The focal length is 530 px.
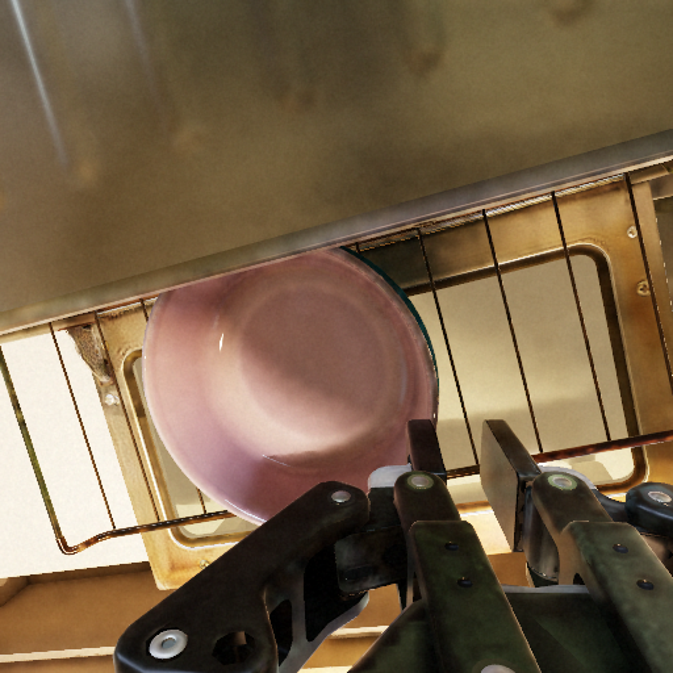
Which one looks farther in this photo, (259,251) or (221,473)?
(221,473)

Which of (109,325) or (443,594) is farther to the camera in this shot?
(109,325)

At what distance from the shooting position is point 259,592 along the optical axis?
88 mm

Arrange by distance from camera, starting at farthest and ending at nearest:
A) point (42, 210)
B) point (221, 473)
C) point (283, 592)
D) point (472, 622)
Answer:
point (221, 473) > point (42, 210) > point (283, 592) > point (472, 622)

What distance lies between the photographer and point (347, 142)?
4.61 inches

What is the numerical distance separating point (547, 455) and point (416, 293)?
119 millimetres

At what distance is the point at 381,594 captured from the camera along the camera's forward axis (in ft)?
1.834

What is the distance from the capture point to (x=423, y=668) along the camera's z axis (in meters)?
0.075

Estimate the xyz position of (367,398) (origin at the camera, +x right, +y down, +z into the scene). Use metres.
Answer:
(0.013, 0.026, 0.222)

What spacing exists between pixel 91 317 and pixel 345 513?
28.6 cm

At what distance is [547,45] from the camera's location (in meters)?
0.106

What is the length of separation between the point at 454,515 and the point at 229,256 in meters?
0.076

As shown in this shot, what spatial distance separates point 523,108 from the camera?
109mm

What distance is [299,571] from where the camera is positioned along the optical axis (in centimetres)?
9.9

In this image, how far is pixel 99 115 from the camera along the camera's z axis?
128 millimetres

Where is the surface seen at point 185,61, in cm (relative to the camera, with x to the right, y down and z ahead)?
(-3.4, -6.3, 12.1)

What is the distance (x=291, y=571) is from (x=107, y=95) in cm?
11.4
